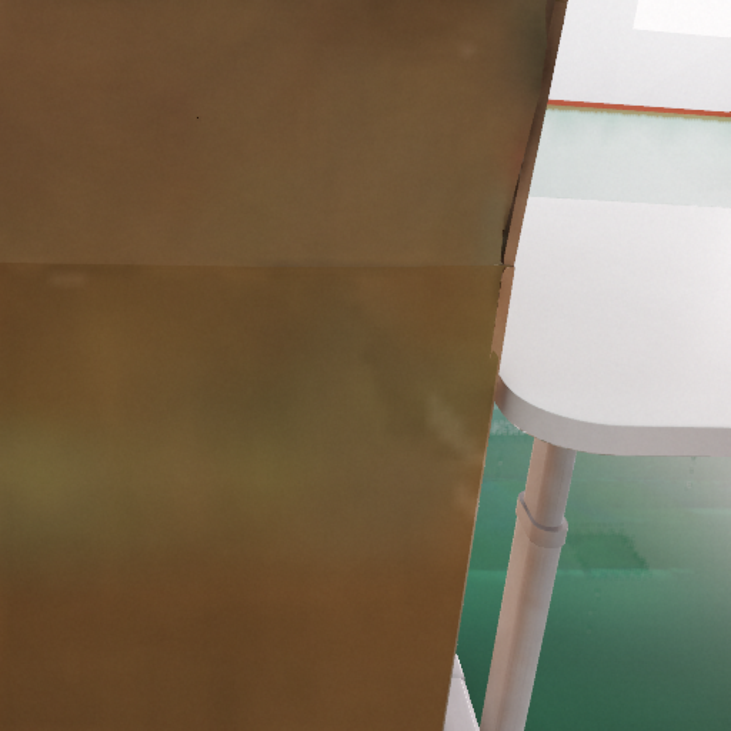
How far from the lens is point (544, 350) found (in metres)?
0.506

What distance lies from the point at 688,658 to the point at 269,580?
3.369 ft

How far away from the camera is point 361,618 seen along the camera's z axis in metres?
0.501

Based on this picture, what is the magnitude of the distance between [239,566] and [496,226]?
0.774 ft

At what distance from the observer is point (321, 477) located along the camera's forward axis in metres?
0.458

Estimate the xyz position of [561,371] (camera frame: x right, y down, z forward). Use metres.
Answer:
(0.112, 0.004, 0.476)

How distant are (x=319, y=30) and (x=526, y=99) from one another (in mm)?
100

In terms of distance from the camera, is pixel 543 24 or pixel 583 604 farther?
pixel 583 604

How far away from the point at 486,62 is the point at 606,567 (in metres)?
1.270

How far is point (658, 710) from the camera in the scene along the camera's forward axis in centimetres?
117.7

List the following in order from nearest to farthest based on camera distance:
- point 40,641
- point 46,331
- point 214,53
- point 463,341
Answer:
point 214,53, point 46,331, point 463,341, point 40,641

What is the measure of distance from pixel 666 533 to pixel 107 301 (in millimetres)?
1438

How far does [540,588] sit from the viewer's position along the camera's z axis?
787mm

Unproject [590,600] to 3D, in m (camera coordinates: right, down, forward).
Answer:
(0.377, 0.393, 1.394)

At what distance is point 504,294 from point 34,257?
231mm

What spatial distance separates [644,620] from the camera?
1357mm

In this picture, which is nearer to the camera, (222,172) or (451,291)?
(222,172)

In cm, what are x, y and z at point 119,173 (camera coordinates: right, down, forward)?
(-11.2, -8.7, 37.7)

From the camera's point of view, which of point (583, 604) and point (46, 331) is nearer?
point (46, 331)

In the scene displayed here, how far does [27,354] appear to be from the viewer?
40.6cm

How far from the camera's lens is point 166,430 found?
43.2 centimetres

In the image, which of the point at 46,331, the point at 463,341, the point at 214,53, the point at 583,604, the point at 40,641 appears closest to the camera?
the point at 214,53

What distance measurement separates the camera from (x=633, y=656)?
50.24 inches
